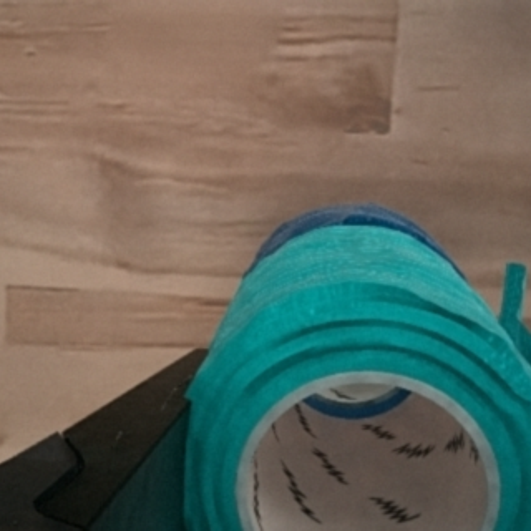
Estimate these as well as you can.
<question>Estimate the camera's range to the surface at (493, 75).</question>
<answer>approx. 18.8 cm</answer>
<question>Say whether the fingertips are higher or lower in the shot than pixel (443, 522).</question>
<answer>higher</answer>
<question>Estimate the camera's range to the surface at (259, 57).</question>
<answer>approx. 19.0 cm</answer>
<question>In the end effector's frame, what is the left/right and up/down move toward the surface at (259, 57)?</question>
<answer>left 2.3 cm, up 3.8 cm</answer>
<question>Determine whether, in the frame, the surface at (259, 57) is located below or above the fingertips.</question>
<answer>above</answer>
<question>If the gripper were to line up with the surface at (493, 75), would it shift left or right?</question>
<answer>right</answer>
